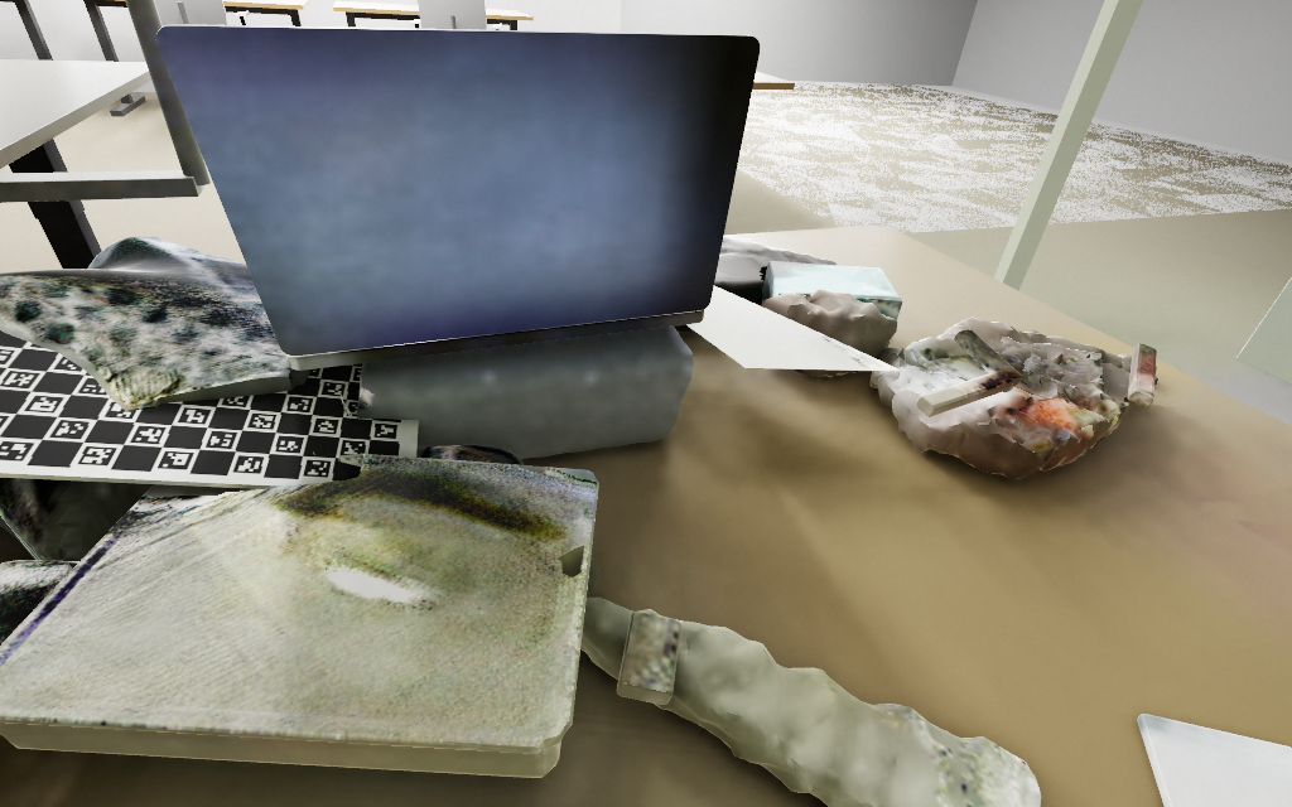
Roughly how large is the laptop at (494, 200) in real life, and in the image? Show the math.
True span ≈ 34.4 cm
Opposite edges: (219, 196), (729, 205)
Apparent span = √((729 - 219)² + (205 - 196)²) = 510 px
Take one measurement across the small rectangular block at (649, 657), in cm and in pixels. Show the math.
True span ≈ 3.0 cm
Opposite edges: (623, 652), (676, 663)
Apparent span = √((676 - 623)² + (663 - 652)²) = 54 px
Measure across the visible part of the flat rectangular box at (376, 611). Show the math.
True span ≈ 28.7 cm
Opposite edges: (49, 592), (582, 623)
Apparent span = √((582 - 49)² + (623 - 592)²) = 534 px
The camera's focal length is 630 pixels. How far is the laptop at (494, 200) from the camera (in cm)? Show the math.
Depth = focal length · true span / apparent span = 630 · 34.4 / 510 = 42.5 cm
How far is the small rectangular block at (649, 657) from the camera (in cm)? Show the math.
Depth = focal length · true span / apparent span = 630 · 3.0 / 54 = 35.0 cm
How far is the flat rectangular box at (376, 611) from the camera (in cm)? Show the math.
Depth = focal length · true span / apparent span = 630 · 28.7 / 534 = 33.9 cm
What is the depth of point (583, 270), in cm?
49.6
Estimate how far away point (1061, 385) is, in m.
0.659
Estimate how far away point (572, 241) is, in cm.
47.5
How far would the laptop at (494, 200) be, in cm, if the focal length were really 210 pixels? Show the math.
Depth = focal length · true span / apparent span = 210 · 34.4 / 510 = 14.2 cm
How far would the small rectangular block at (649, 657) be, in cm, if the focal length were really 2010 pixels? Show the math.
Depth = focal length · true span / apparent span = 2010 · 3.0 / 54 = 111.7 cm
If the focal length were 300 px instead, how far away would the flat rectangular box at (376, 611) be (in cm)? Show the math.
Depth = focal length · true span / apparent span = 300 · 28.7 / 534 = 16.1 cm
